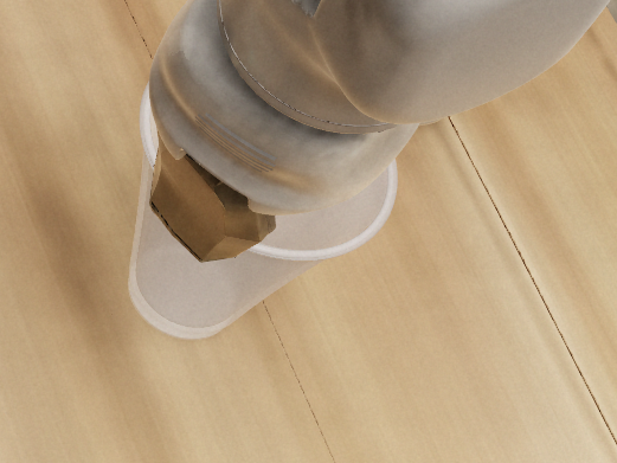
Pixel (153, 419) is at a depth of 810 millimetres.
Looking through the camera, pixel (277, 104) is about 568 millimetres away.
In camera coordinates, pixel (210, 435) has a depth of 817 millimetres.
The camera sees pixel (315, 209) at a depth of 612 millimetres.
